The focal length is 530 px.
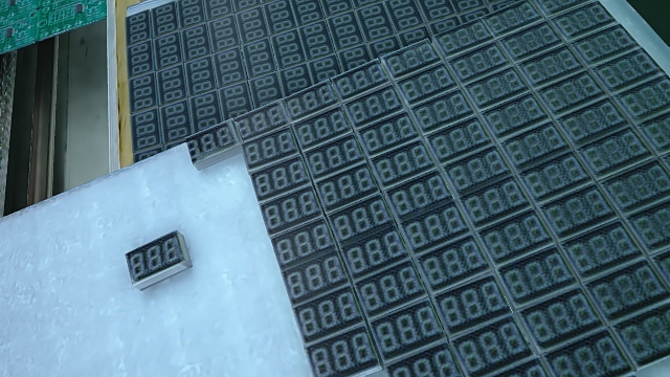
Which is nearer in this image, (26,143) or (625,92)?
(625,92)

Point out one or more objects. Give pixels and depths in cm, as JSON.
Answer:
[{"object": "seven-segment display", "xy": [548, 67], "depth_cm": 21.7}]

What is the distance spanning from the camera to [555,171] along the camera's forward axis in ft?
0.646

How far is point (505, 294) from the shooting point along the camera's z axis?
0.605 ft

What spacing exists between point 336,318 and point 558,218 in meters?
0.087

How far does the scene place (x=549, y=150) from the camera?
0.659 ft

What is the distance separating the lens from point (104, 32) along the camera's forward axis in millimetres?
573

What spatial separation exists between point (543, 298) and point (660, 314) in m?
0.035

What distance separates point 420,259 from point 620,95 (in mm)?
101

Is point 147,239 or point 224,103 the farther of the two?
point 224,103

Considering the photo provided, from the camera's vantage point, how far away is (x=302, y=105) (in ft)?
0.761

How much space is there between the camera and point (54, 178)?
1.639 ft

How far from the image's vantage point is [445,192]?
201mm

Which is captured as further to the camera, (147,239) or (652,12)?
(652,12)

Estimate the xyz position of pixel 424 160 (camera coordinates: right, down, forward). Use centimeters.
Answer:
(3.5, -1.1, 20.9)

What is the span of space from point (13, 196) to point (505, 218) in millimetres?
478

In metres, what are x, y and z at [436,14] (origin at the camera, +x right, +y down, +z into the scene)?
(0.050, -0.086, 0.262)

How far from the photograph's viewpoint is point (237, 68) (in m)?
0.270
